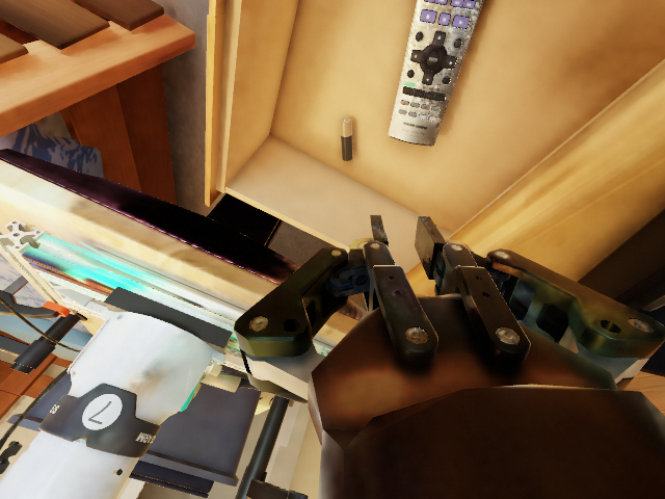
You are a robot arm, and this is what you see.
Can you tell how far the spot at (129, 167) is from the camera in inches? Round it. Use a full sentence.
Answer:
The spot at (129, 167) has a depth from the camera of 37 in.
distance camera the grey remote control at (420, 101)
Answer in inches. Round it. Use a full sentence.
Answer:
The grey remote control at (420, 101) lies at roughly 10 in from the camera.
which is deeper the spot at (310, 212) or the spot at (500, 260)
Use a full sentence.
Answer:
Measured from the camera, the farther of the spot at (310, 212) and the spot at (500, 260) is the spot at (310, 212).
